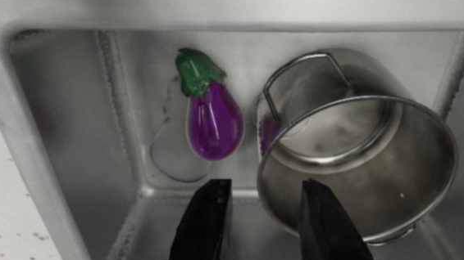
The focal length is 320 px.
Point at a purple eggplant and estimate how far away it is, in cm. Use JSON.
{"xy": [207, 106], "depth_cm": 18.7}
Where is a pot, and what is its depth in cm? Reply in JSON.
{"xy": [348, 105], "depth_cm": 20.5}
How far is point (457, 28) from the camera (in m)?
0.109
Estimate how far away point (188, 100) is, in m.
0.205
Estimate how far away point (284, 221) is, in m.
0.169
